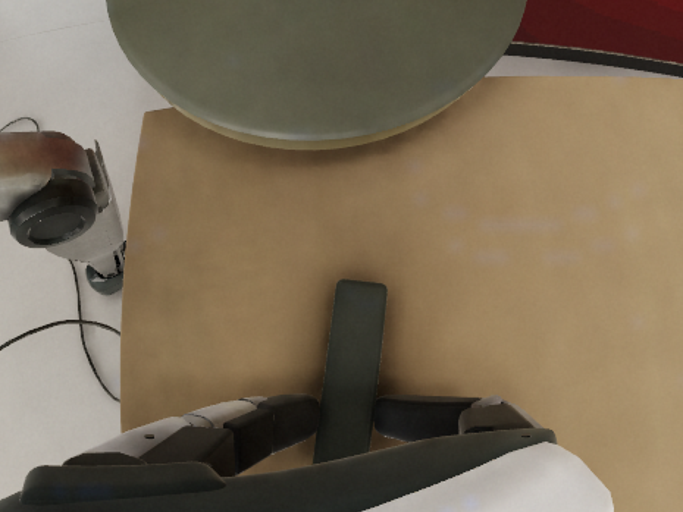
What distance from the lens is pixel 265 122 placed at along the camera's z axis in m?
0.152

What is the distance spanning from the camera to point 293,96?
153 millimetres

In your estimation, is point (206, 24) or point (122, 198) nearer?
point (206, 24)

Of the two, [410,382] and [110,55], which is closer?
[410,382]

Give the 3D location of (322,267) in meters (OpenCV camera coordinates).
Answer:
(-0.008, 0.005, 0.181)

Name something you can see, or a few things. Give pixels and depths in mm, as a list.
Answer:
- table lamp [291, 31]: 151 mm
- dark rectangular bar [359, 380]: 155 mm

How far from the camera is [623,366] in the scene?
0.527 ft

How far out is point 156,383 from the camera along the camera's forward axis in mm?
171

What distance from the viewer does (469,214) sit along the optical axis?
18.3 centimetres

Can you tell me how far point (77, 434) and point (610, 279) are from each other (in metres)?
0.770

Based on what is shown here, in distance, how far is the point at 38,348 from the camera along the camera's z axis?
0.649 metres

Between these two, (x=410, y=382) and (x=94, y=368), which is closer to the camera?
(x=410, y=382)

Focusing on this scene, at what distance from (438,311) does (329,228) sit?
0.057 m

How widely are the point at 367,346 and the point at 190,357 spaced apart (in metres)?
0.075

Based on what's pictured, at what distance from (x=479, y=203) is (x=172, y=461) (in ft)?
0.511

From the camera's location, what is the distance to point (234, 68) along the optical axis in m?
0.150

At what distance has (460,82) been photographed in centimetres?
15.9

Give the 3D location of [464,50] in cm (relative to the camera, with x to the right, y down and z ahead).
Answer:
(5.1, -8.2, 15.8)
